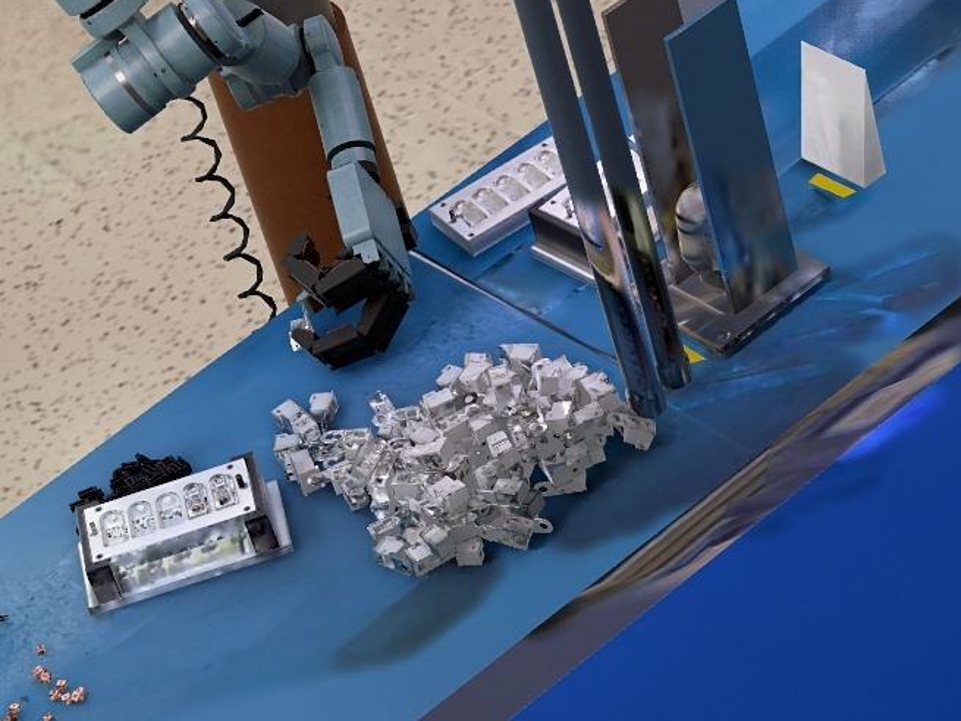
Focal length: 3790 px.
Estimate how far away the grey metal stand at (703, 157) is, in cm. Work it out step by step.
Real size ≈ 12.5 cm
Opposite edges: (644, 178), (767, 135)
Size in the image = √((767 - 644)² + (178 - 135)²) = 130 px
Depth = focal length · real size / size in the image = 3790 · 12.5 / 130 = 364.4 cm
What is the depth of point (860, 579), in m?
3.206
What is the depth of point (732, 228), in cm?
346.8
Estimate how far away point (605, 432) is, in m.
3.431
